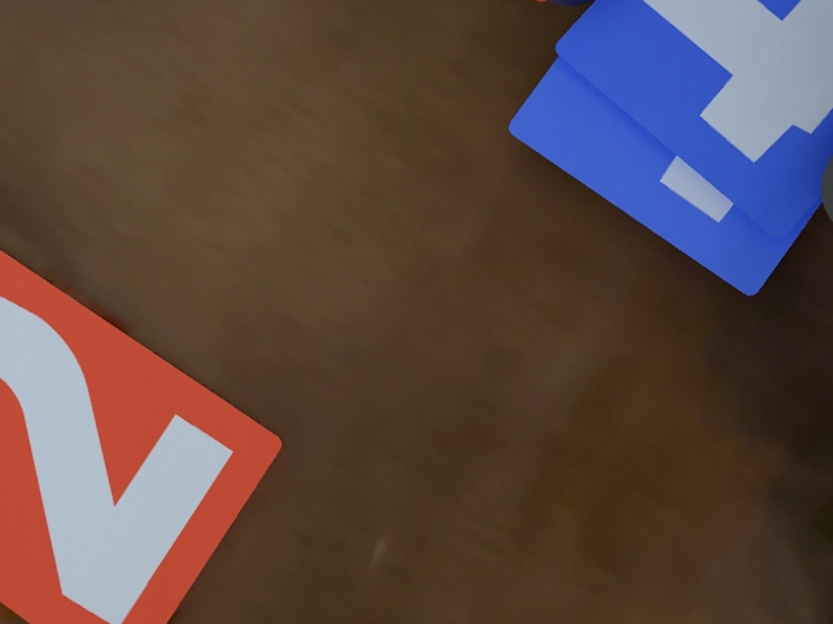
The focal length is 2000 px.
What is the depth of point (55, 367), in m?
0.555
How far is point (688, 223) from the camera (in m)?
0.511
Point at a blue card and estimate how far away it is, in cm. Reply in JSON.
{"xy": [671, 199], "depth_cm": 51.3}
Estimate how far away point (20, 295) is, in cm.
56.1
